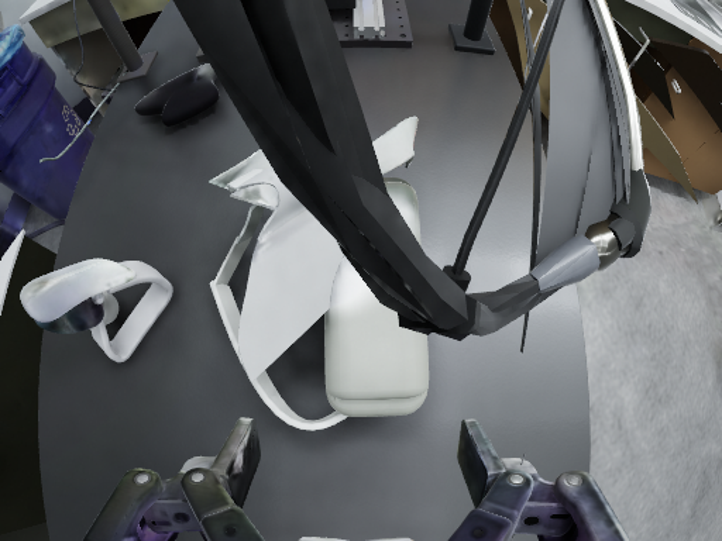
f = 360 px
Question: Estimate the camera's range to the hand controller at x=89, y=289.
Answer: around 20.3 centimetres

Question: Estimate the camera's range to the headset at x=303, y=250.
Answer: around 22.2 centimetres

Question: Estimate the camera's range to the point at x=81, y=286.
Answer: around 19.6 centimetres

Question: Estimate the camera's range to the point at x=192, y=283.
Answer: around 30.9 centimetres

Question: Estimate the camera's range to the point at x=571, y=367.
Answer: around 28.2 centimetres

